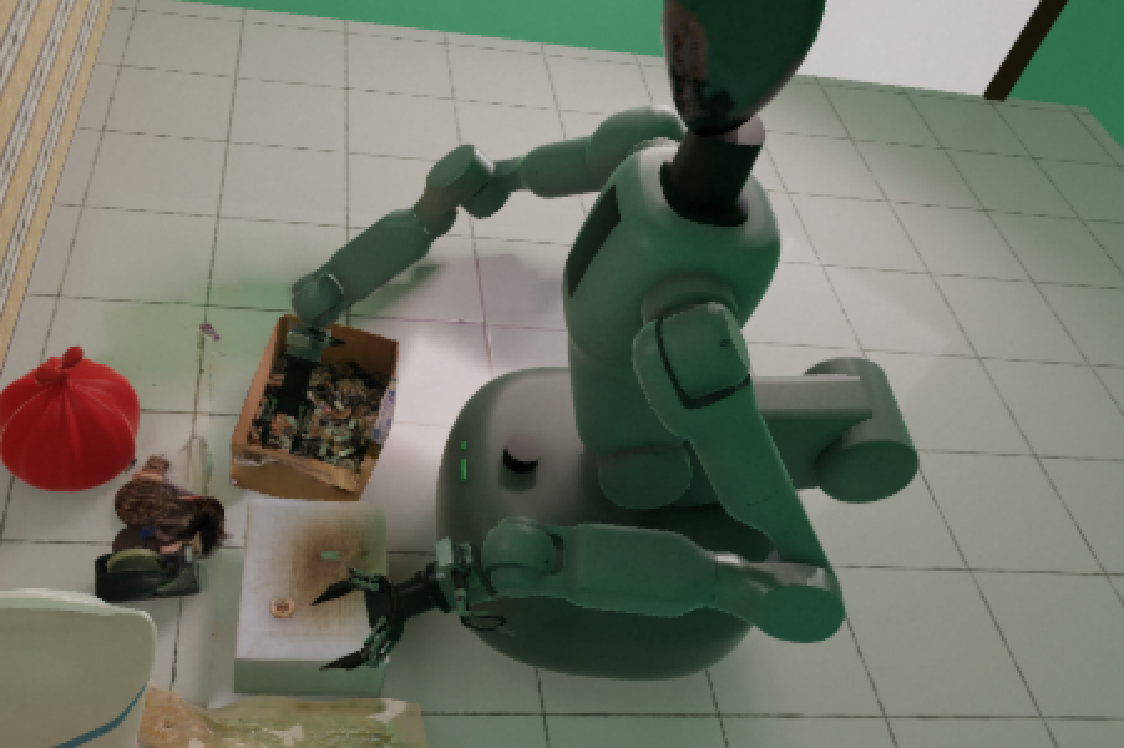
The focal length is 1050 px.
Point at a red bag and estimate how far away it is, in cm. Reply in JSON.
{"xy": [88, 430], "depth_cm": 178.5}
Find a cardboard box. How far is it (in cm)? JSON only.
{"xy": [347, 484], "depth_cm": 186.4}
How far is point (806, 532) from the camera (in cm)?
128.9
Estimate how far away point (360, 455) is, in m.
1.99
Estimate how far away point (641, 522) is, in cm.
166.4
